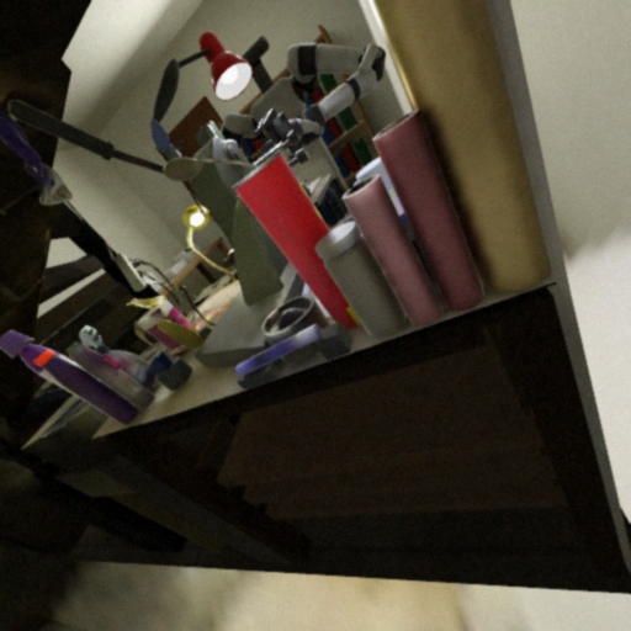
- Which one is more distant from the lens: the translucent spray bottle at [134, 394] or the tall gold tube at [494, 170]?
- The translucent spray bottle, I'd say.
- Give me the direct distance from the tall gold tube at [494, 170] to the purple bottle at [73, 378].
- They're about 29.8 inches apart.
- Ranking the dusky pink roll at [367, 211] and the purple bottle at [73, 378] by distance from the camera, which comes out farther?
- I think the purple bottle.
